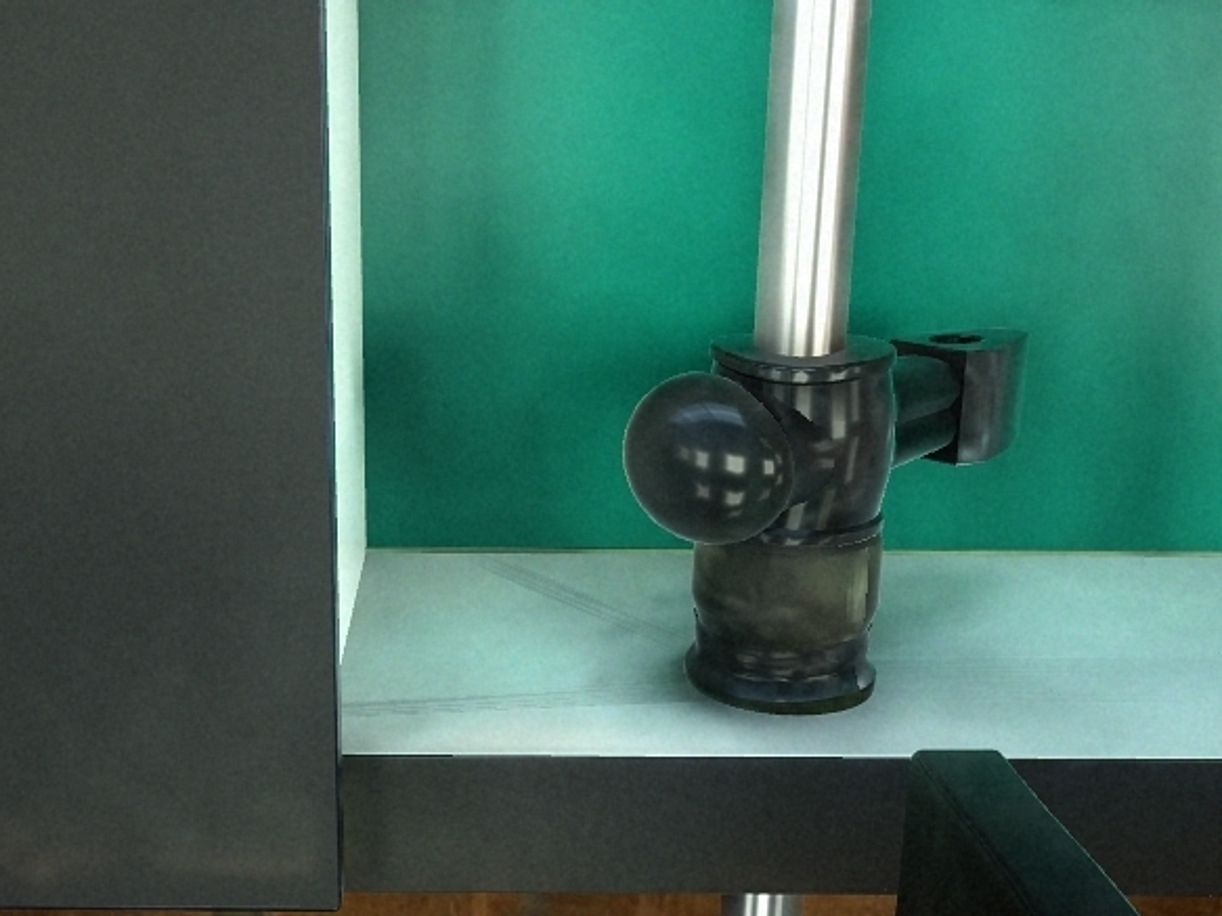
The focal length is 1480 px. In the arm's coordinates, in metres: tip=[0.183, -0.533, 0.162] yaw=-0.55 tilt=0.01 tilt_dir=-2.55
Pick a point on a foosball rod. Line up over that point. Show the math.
Foosball rod: pixel (761, 489)
Where the gripper would land: (447, 376)
Error right in the picture ≈ 0.051 m
Error up in the picture ≈ 0.002 m
Picture right, in the arm's axes = (cos(yaw), sin(yaw)) = (cos(-0.55), sin(-0.55)) = (0.853, -0.523)
Picture up, in the arm's axes = (-sin(yaw), cos(yaw)) = (0.523, 0.853)
Move = error right × picture right + error up × picture up = 0.051 × (0.853, -0.523) + 0.002 × (0.523, 0.853) = (0.045, -0.025) m
Target = tip + move = (0.183, -0.533) + (0.045, -0.025) = (0.228, -0.558) m
Length of the move = √(0.045² + (-0.025)²) = 0.051 m
Lined up before moving (within 0.02 m)? 0.051 ≥ 0.02, so no
